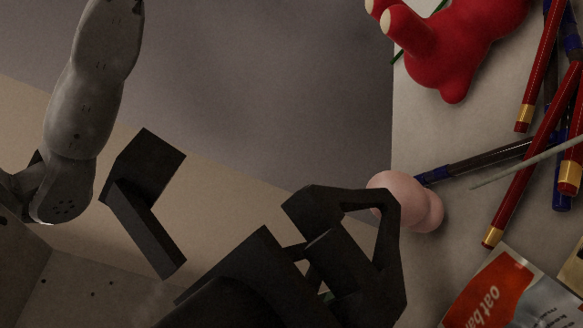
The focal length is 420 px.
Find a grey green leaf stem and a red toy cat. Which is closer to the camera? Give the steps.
Grey green leaf stem: pixel (542, 157), depth ≈ 21.1 cm
Red toy cat: pixel (455, 32), depth ≈ 30.7 cm
Compare the depths: 21.1 < 30.7
Closer: grey green leaf stem
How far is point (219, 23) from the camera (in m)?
0.804
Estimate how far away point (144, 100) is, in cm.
102.8
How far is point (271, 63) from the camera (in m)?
0.870
